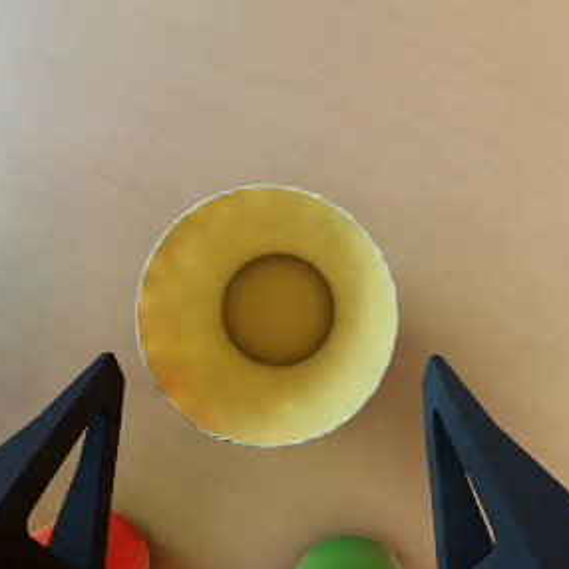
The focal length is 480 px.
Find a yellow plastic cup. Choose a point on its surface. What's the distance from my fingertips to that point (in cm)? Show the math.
Where the fingertips would meet: pixel (268, 368), depth ≈ 13.6 cm
Yellow plastic cup: pixel (261, 351), depth ≈ 21.5 cm
Forward = object depth - fingertip depth = 21.5 - 13.6 = 7.9 cm
Right of the fingertips ≈ -1.0 cm
Down from the fingertips ≈ 0.3 cm
Straight-line distance = √(forward² + right² + down²) = √(7.9² + (-1.0)² + 0.3²) = 8.0 cm
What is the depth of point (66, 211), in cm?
21.6
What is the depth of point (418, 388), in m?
0.219
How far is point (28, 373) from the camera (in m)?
0.216
